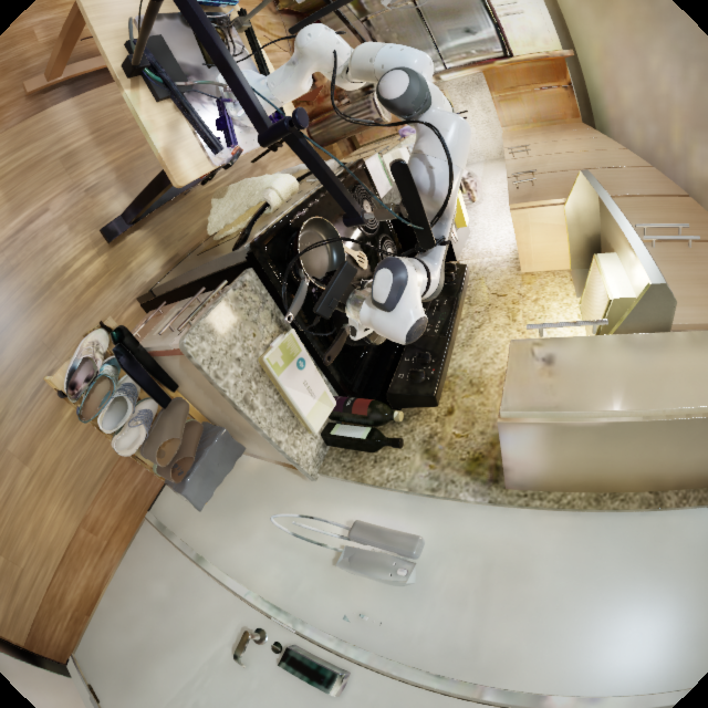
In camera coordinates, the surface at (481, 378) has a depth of 1.002 metres.
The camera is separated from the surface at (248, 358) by 0.799 metres.
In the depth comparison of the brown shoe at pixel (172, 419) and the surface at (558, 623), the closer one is the surface at (558, 623).
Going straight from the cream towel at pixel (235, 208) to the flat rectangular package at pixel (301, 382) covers 0.594 metres.
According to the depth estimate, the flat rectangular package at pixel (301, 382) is 0.869 metres from the camera.
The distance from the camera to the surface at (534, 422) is 0.511 metres.
